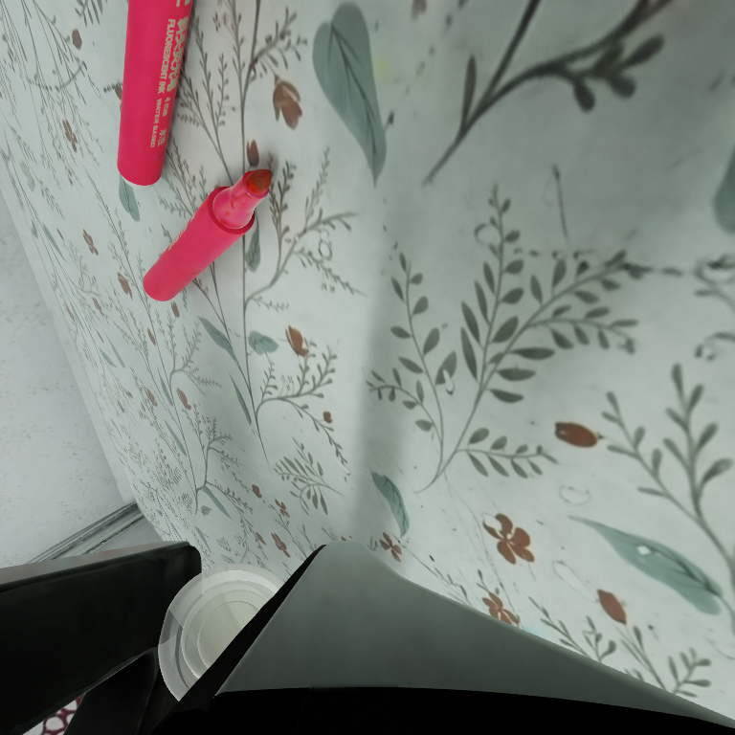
| depth at the red pen near 154,30 | 13.8 cm |
| nearer to lens (the point at 338,67 / the point at 563,195) | the point at 563,195 |
| camera-to-point at 531,33 distance | 8.4 cm |
